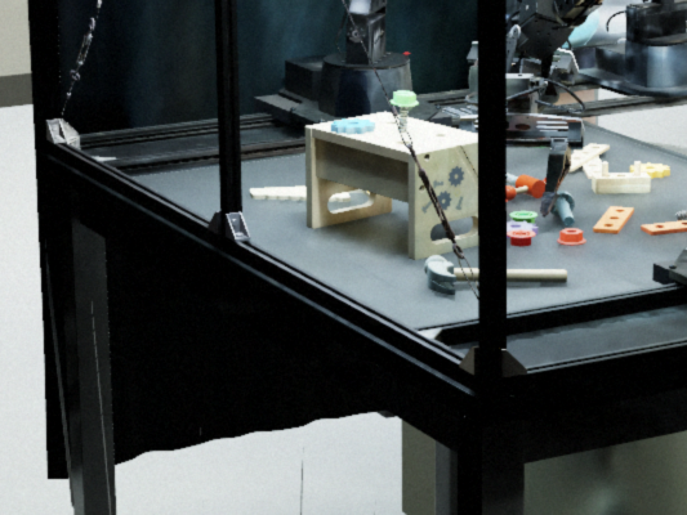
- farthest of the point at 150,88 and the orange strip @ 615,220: the point at 150,88
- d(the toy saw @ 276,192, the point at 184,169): 21cm
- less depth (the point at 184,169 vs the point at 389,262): the point at 389,262
